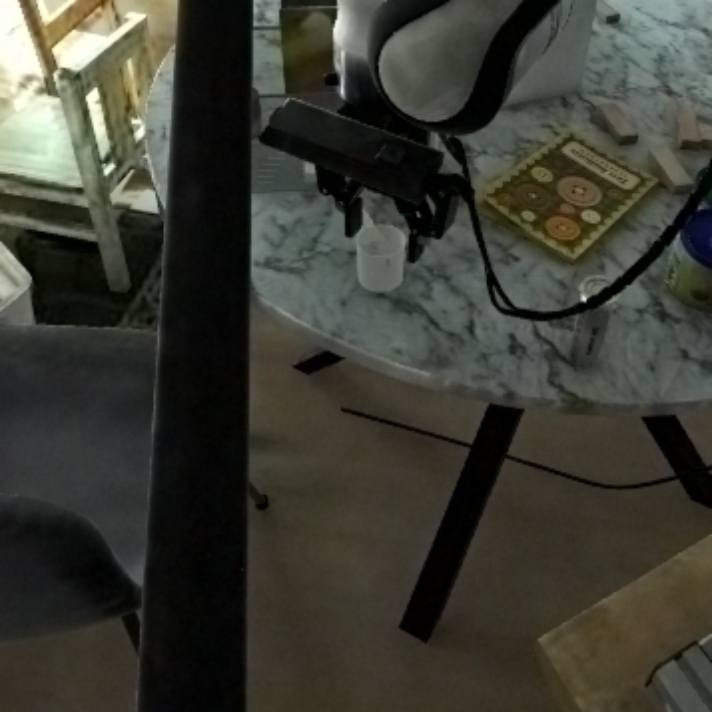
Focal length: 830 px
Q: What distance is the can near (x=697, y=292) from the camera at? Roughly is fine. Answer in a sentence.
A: The can near (x=697, y=292) appears at a camera distance of 78cm.
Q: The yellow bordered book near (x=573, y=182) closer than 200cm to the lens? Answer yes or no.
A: yes
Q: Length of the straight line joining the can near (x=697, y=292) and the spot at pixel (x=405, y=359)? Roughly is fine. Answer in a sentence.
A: The segment joining the can near (x=697, y=292) and the spot at pixel (x=405, y=359) has a length of 30cm.
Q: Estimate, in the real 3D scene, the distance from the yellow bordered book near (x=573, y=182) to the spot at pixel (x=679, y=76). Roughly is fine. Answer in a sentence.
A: The distance of the yellow bordered book near (x=573, y=182) from the spot at pixel (x=679, y=76) is about 34cm.
